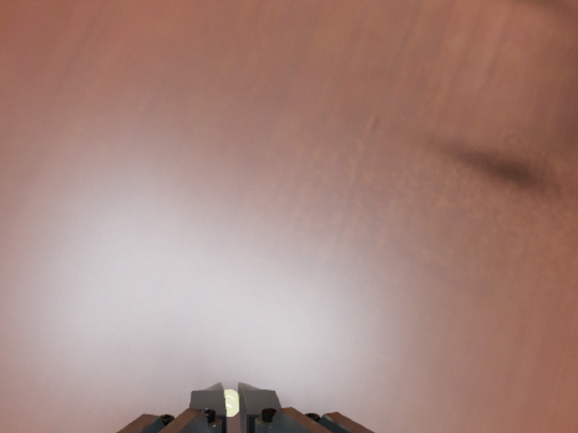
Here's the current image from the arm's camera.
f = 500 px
Question: So how far away from us is the spot at pixel [0, 113] in this picture in mm? Answer in a sentence.
Answer: The estimated depth of the spot at pixel [0, 113] from the camera is 288 mm.

Question: How far off is the spot at pixel [340, 176] from the spot at pixel [297, 237] in mm? Answer in a sentence.
Answer: The distance separating the spot at pixel [297, 237] and the spot at pixel [340, 176] is roughly 46 mm.

Question: From this vantage point, how far off is the spot at pixel [297, 237] in mm? Answer in a sentence.
Answer: The z-distance from the camera to the spot at pixel [297, 237] is 295 mm.

Question: Determine whether the spot at pixel [194, 290] is positioned at a distance of less than 100 mm from the camera.
Answer: No.

Question: Say the depth of the spot at pixel [50, 317]. In mm, please. Answer in a sentence.
Answer: The z-distance from the camera to the spot at pixel [50, 317] is 262 mm.

Question: Give me the depth of the spot at pixel [232, 367]. In mm, please. Answer in a sentence.
Answer: The camera sees the spot at pixel [232, 367] at a depth of 271 mm.

Question: In the actual world, the spot at pixel [0, 113] is how far from the spot at pixel [194, 290] in mm? Answer in a sentence.
Answer: A string stretched from the spot at pixel [0, 113] to the spot at pixel [194, 290] would measure 158 mm.

